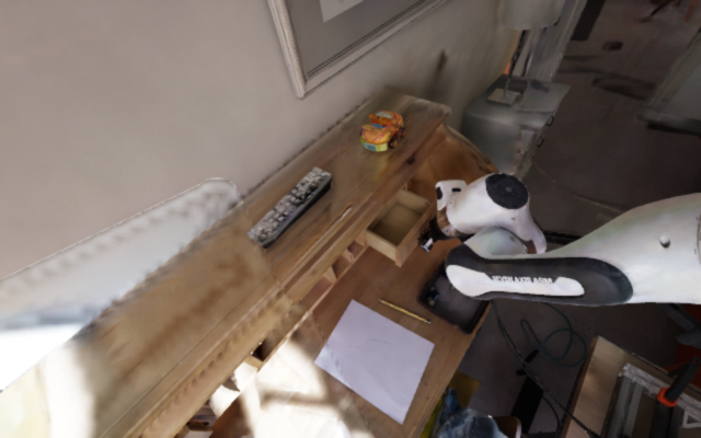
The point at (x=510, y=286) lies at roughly thirty-eight centimetres from the camera.
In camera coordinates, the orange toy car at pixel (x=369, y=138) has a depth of sixty-five centimetres.
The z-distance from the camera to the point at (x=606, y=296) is twenty-nine centimetres.
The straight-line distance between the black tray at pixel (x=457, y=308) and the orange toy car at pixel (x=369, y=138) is fifty-seven centimetres.
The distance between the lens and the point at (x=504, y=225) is forty-seven centimetres.
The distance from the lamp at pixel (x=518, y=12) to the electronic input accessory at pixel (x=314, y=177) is one hundred thirty centimetres.
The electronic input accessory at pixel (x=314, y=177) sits sixty-one centimetres from the camera.
